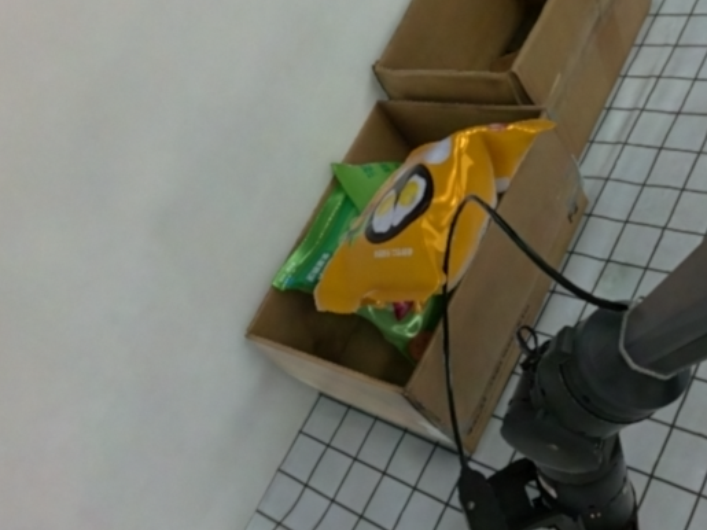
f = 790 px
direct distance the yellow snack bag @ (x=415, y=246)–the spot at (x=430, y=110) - 265 mm
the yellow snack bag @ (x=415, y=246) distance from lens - 625 mm
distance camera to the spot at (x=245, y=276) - 783 mm
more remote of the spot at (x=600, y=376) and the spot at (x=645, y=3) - the spot at (x=645, y=3)
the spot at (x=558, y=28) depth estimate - 785 mm
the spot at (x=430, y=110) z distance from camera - 842 mm
